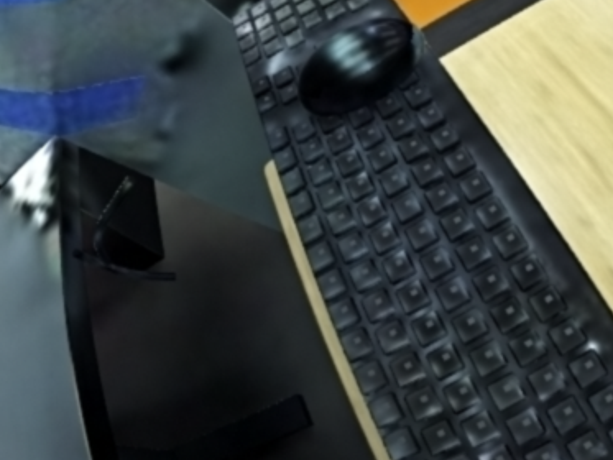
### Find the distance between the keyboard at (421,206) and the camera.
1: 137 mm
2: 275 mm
2: 275 mm

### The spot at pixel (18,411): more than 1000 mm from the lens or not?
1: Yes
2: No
2: No

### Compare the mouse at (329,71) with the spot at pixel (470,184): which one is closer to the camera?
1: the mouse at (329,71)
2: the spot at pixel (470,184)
2: the spot at pixel (470,184)

